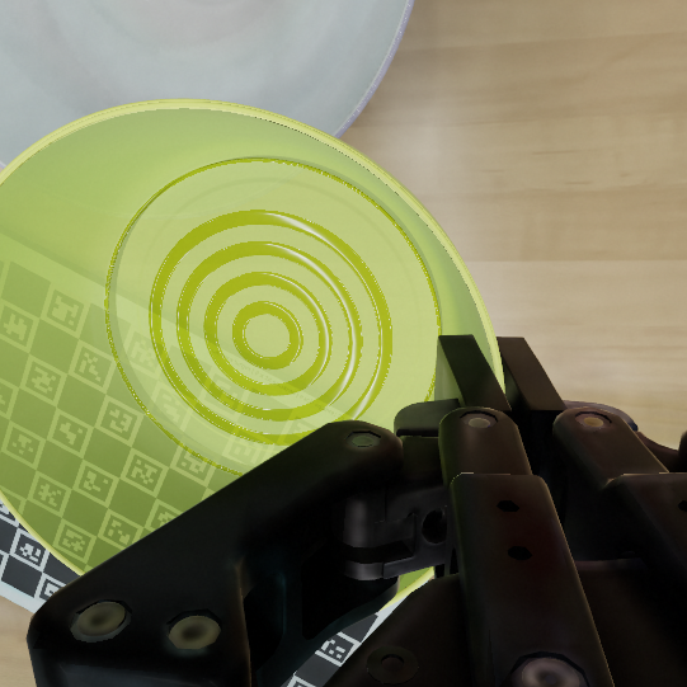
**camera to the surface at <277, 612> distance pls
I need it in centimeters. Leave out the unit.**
10.8

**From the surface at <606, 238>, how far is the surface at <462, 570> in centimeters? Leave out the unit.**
24.3

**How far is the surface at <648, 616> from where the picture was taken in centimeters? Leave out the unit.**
9.0

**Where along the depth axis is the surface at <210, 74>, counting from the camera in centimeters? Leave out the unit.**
29.9

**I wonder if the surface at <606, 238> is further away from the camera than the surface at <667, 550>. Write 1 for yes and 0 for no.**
1

